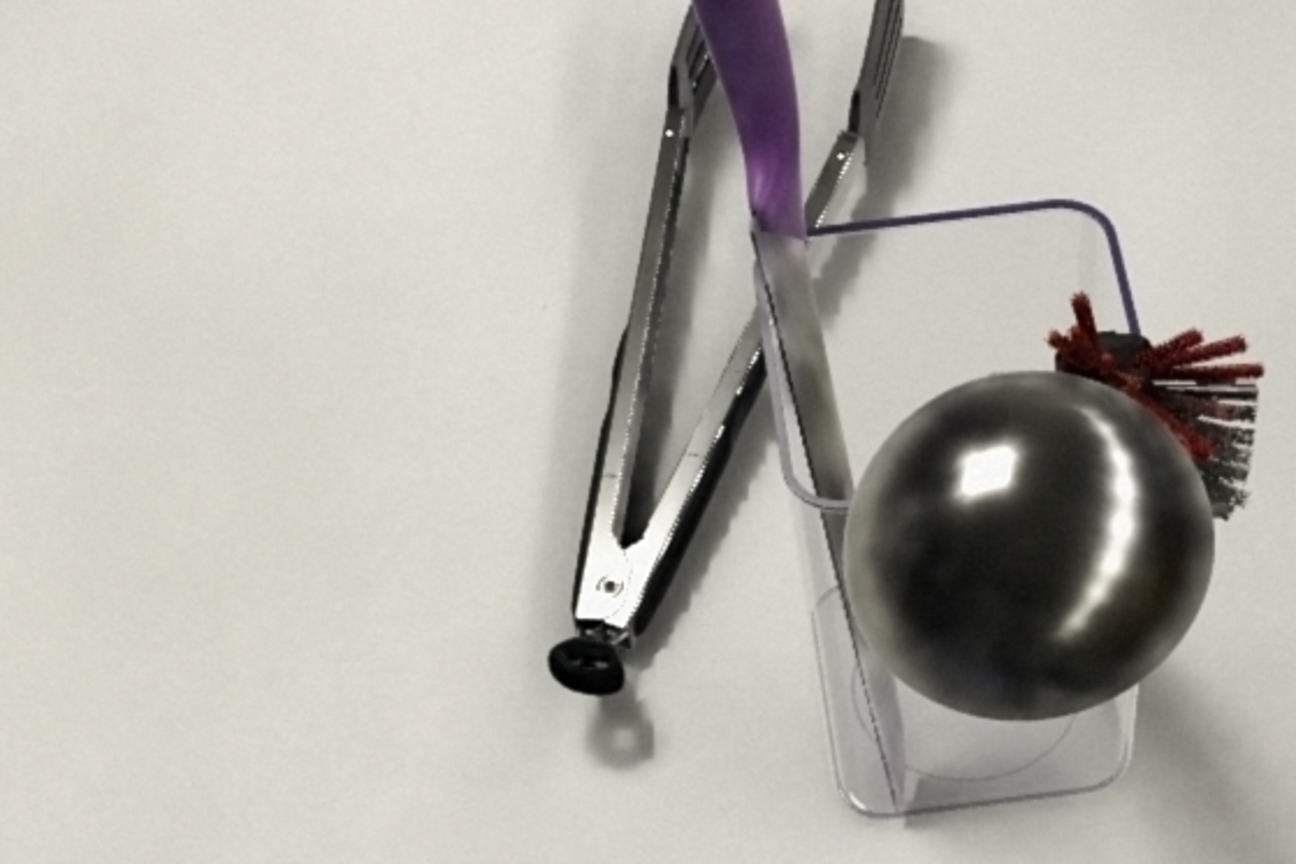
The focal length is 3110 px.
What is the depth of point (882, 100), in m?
1.156
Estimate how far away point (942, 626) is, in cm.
71.4
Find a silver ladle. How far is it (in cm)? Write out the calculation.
Location: (956, 557)
Edges: (897, 677), (1156, 418)
Size in pixels = √((1156 - 897)² + (677 - 418)²) = 366 px
Real size ≈ 8.6 cm
Distance = focal length · real size / size in pixels = 3110 · 8.6 / 366 = 73.1 cm
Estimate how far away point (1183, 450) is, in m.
0.738
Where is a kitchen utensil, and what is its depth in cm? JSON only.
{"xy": [1109, 362], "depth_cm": 76.0}
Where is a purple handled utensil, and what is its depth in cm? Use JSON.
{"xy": [736, 26], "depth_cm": 84.9}
